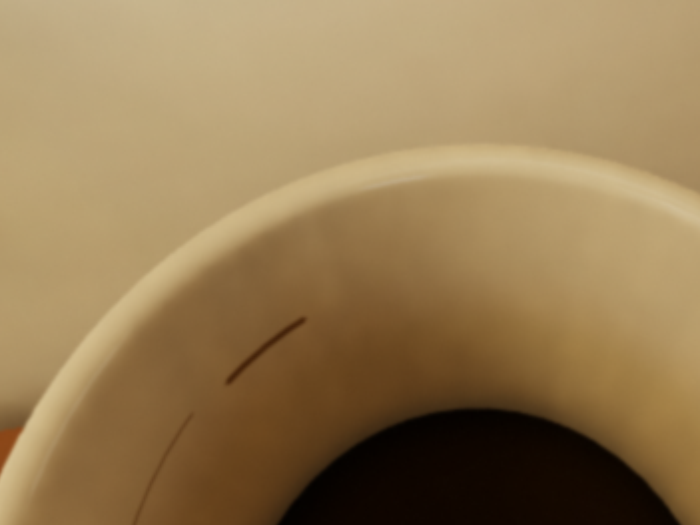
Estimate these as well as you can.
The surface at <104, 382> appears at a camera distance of 0.076 m.
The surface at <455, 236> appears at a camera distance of 0.092 m.
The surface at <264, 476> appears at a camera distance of 0.117 m.
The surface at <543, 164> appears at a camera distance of 0.080 m.
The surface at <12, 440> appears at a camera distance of 0.202 m.
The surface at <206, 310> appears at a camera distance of 0.084 m.
